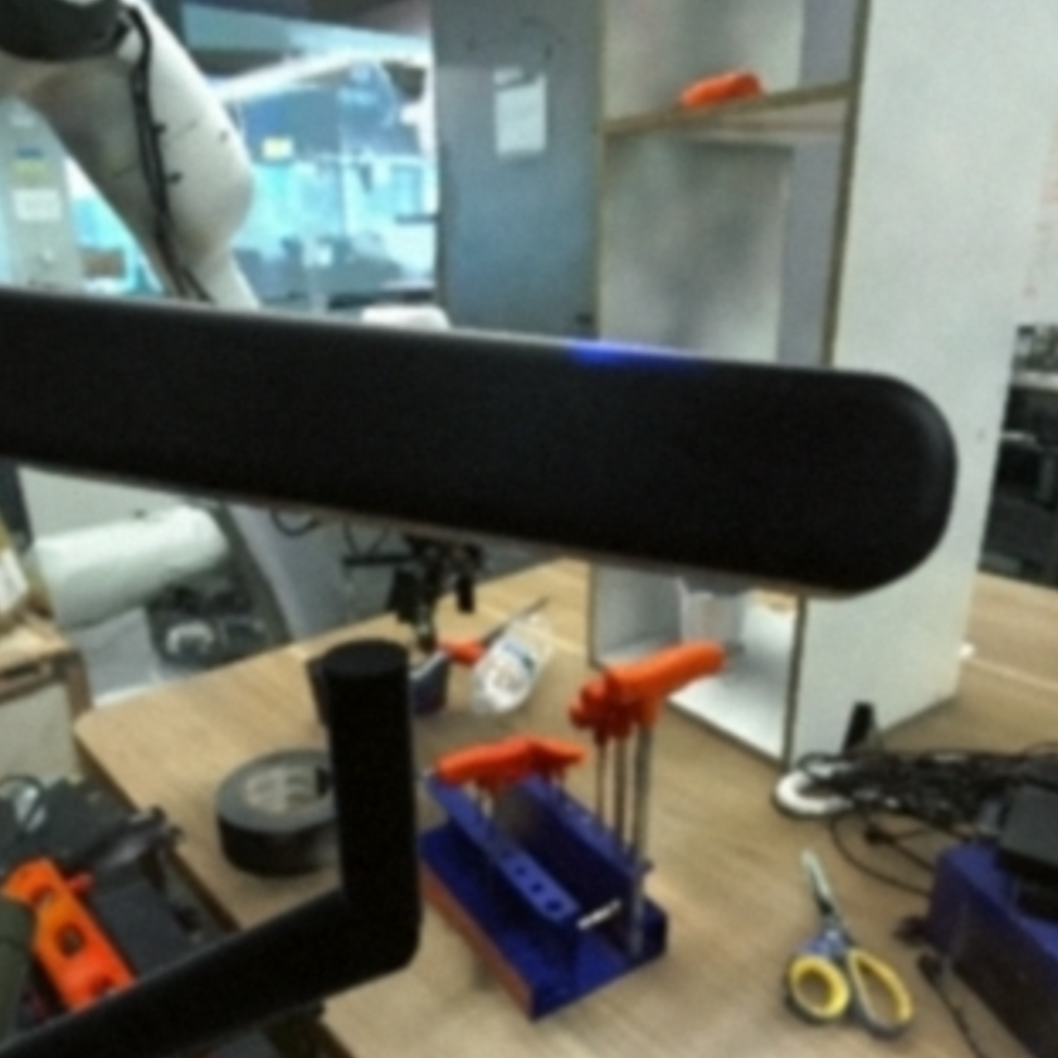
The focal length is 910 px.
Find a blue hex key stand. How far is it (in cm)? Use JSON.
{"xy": [567, 913], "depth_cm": 60.9}
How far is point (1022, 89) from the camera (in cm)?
81.1
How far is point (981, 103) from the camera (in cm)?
78.3
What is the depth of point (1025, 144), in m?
0.838
